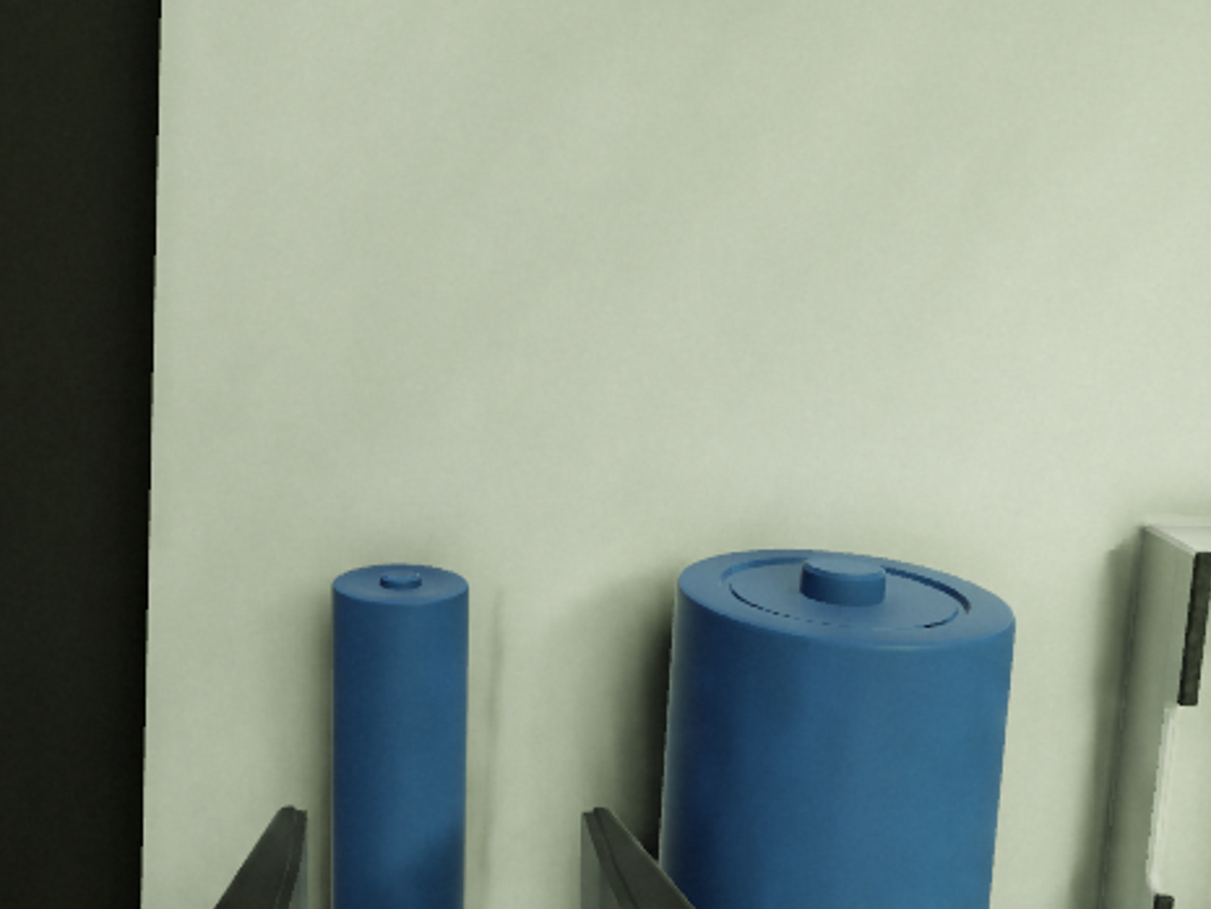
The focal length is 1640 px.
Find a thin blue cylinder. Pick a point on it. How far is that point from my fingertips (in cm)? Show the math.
Where the fingertips would meet: pixel (444, 867), depth ≈ 16.2 cm
Thin blue cylinder: pixel (404, 787), depth ≈ 17.1 cm
Ahead = object depth - fingertip depth = 17.1 - 16.2 = 0.9 cm
Right of the fingertips ≈ -0.4 cm
Down from the fingertips ≈ -0.5 cm
Total distance = sqrt(ahead^2 + right^2 + down^2) = sqrt(0.9^2 + (-0.4)^2 + (-0.5)^2) = 1.1 cm
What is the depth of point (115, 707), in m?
0.192
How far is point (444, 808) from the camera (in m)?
0.173
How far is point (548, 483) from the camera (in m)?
0.182
